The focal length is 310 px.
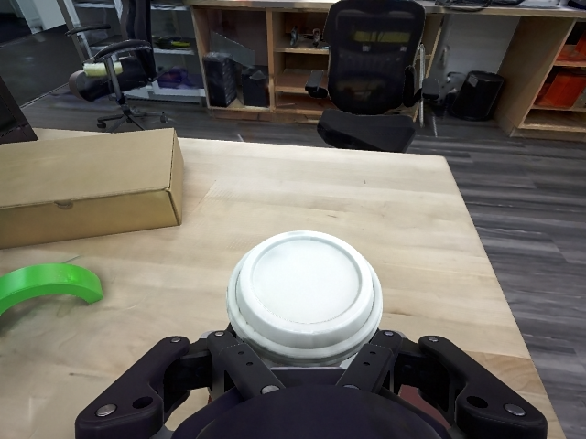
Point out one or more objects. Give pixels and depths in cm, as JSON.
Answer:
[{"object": "green arch", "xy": [79, 282], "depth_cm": 42.4}, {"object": "brown cardboard box", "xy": [68, 198], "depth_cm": 49.3}]

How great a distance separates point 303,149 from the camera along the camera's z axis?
0.774 m

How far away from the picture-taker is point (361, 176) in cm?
69.2

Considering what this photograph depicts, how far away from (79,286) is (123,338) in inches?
3.66

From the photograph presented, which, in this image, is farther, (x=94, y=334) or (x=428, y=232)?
(x=428, y=232)

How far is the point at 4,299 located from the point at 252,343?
1.320 feet

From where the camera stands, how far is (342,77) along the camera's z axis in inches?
66.00

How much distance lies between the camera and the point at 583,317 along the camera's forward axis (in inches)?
55.75

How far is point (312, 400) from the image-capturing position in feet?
0.209

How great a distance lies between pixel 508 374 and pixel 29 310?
2.083 feet

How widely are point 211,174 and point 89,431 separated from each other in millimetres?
633

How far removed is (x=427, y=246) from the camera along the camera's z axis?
0.537m

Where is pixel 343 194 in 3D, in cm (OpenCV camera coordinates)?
(10.4, -5.1, 64.2)

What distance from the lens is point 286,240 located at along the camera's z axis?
18.1 centimetres

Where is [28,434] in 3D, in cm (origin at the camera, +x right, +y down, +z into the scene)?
(-27.8, 22.7, 33.1)

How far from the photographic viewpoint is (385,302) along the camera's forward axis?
45.5 centimetres

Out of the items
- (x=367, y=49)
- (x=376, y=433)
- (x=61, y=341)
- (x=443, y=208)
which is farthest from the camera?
(x=367, y=49)

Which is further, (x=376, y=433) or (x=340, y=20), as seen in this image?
(x=340, y=20)
